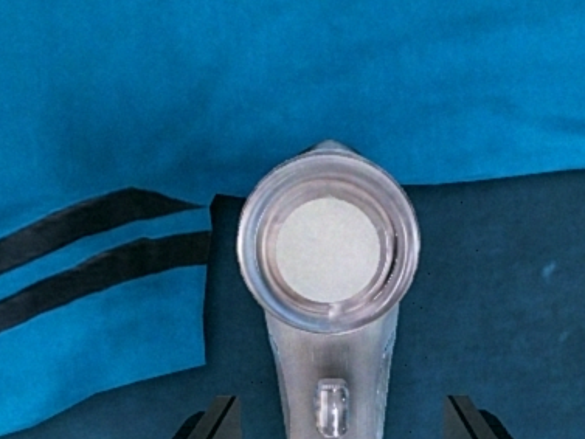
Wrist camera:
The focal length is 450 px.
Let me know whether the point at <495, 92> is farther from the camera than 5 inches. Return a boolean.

True

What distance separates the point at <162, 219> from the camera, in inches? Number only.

9.3

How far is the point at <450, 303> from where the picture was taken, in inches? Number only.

9.1

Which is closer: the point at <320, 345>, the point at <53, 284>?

point at <320, 345>

